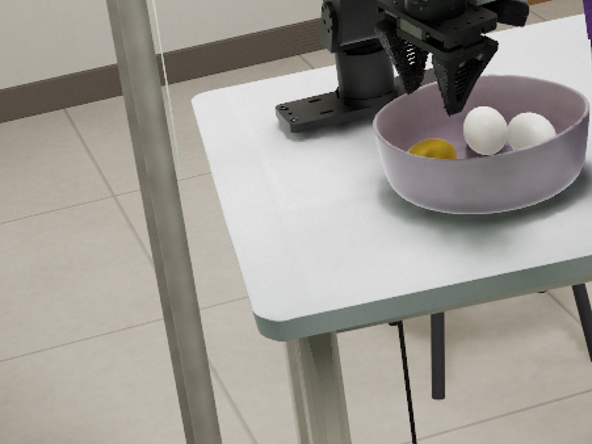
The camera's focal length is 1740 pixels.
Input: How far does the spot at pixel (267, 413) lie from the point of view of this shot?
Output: About 2.81m.
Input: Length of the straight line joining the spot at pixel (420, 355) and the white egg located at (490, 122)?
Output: About 1.22m.
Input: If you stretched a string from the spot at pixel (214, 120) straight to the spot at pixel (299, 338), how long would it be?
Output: About 0.44m.
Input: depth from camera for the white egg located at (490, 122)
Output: About 1.73m.
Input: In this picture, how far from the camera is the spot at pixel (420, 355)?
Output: About 2.91m.
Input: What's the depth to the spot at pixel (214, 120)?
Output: About 1.96m.
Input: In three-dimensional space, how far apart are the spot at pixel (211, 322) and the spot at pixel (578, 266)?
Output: About 1.62m.
